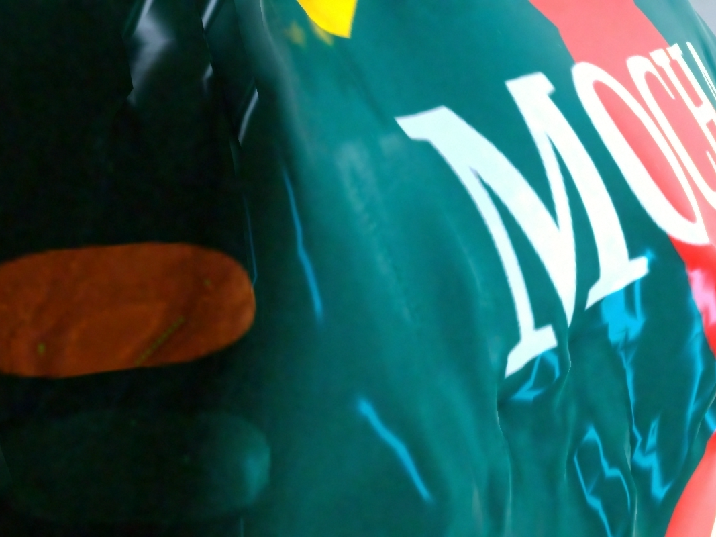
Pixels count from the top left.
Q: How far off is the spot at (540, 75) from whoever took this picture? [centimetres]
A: 10.2 cm
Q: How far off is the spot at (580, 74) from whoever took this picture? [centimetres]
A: 11.1 cm
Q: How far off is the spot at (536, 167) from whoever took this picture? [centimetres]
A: 9.0 cm
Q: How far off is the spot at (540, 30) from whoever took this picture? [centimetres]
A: 11.1 cm
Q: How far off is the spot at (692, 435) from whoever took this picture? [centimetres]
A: 10.7 cm
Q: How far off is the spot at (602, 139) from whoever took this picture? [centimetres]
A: 10.4 cm
